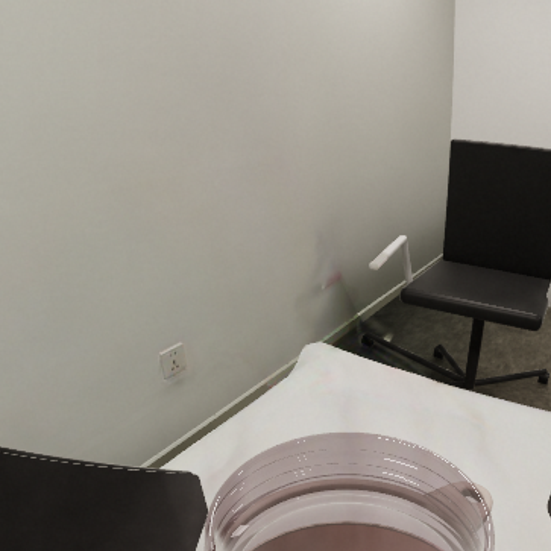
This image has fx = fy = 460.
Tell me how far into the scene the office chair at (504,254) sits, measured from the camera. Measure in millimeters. 1508mm
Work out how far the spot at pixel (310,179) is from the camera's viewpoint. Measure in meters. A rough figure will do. 1.75m
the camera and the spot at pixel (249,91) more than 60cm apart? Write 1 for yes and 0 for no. 1
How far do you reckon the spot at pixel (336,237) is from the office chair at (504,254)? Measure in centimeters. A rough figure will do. 74cm
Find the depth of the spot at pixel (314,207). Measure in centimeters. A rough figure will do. 181cm
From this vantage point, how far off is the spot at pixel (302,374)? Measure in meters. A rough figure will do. 0.51m
